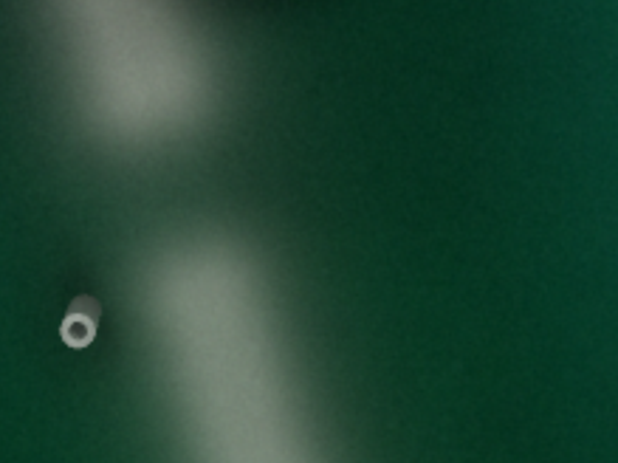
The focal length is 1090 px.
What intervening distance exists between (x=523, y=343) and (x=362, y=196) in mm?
34

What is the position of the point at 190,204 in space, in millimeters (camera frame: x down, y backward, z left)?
(-4, -165, 18)

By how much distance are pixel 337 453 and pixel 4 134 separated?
0.235 ft

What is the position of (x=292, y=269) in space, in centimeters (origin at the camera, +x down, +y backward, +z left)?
(0.6, -16.9, 0.3)

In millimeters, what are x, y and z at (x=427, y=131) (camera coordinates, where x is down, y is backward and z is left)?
(-15, -167, -18)

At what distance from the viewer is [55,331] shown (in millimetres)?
167

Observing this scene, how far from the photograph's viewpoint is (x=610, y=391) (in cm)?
17.8

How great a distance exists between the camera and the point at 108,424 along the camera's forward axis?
0.562 feet

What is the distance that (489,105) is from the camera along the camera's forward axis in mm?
167

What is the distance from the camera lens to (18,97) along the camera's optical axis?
15.9cm

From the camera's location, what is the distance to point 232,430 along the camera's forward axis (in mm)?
174

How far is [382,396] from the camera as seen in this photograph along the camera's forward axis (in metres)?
0.175

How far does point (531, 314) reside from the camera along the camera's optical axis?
17.5 centimetres

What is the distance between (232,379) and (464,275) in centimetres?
3.9

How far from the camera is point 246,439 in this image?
17.4 centimetres
